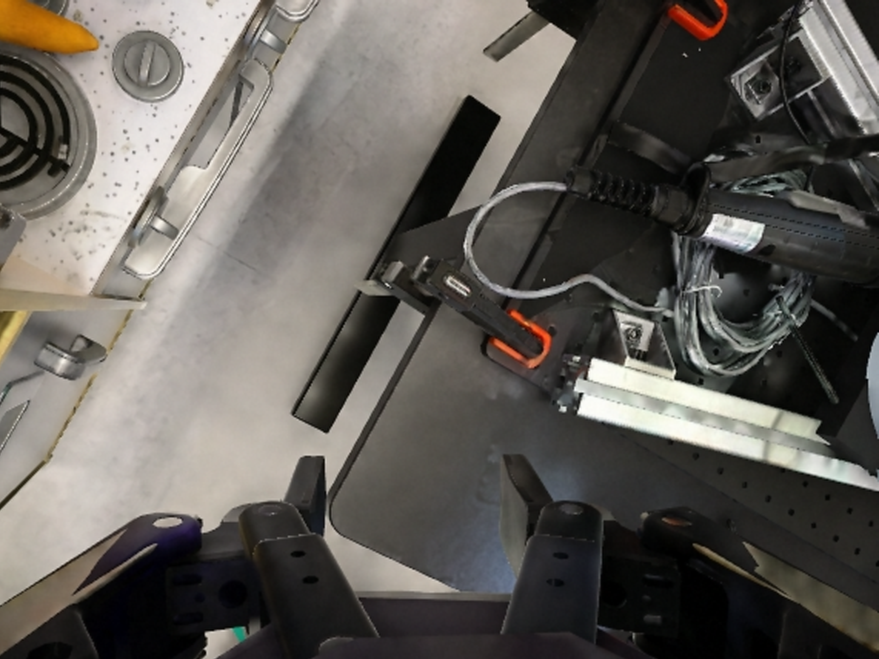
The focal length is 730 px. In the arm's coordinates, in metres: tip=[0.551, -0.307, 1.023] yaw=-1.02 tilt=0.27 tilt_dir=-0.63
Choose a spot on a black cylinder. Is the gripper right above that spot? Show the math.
Black cylinder: pixel (832, 237)
Spot straight below the gripper: (235, 337)
Gap right in the picture: about 0.365 m
Gap up in the picture: about 0.095 m
Picture right, in the arm's axes = (cos(yaw), sin(yaw)) = (cos(-1.02), sin(-1.02)) = (0.523, -0.852)
Picture up, in the arm's axes = (-sin(yaw), cos(yaw)) = (0.852, 0.523)
Move = gap right * picture right + gap up * picture up = 0.365 * (0.523, -0.852) + 0.095 * (0.852, 0.523) = (0.272, -0.261) m
New position = tip + move = (0.551, -0.307) + (0.272, -0.261) = (0.823, -0.568) m
Distance to move = sqrt(0.272^2 + (-0.261)^2) = 0.377 m
Lined up (within 0.02 m)? 0.377 >= 0.02, so no
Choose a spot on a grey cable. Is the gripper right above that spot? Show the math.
Grey cable: pixel (761, 322)
Spot straight below the gripper: (235, 337)
Gap right in the picture: about 0.345 m
Gap up in the picture: about 0.037 m
Picture right, in the arm's axes = (cos(yaw), sin(yaw)) = (cos(-1.02), sin(-1.02)) = (0.523, -0.852)
Picture up, in the arm's axes = (-sin(yaw), cos(yaw)) = (0.852, 0.523)
Move = gap right * picture right + gap up * picture up = 0.345 * (0.523, -0.852) + 0.037 * (0.852, 0.523) = (0.212, -0.275) m
New position = tip + move = (0.551, -0.307) + (0.212, -0.275) = (0.763, -0.582) m
Distance to move = sqrt(0.212^2 + (-0.275)^2) = 0.347 m
Lined up (within 0.02 m)? 0.347 >= 0.02, so no
